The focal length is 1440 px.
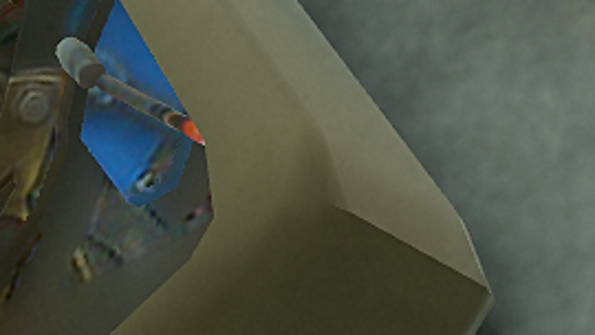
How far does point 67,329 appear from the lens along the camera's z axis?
0.448 metres

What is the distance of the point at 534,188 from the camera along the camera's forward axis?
15.34 inches

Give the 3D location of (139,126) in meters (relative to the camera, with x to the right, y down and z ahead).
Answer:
(-0.049, -0.013, 0.445)

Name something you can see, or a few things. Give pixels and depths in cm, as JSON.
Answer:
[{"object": "pliers", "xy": [36, 142], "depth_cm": 46.9}]

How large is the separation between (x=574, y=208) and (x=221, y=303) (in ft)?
0.374

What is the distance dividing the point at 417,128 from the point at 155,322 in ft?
0.421

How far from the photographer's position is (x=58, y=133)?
467 millimetres

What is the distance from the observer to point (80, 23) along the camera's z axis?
0.476 m

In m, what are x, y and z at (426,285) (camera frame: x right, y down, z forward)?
(0.030, 0.028, 0.344)

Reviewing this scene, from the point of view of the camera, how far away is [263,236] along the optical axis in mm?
310

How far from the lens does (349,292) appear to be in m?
0.325

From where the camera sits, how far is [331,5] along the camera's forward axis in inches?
17.80

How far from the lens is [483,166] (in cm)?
40.1

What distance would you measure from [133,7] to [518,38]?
4.58 inches
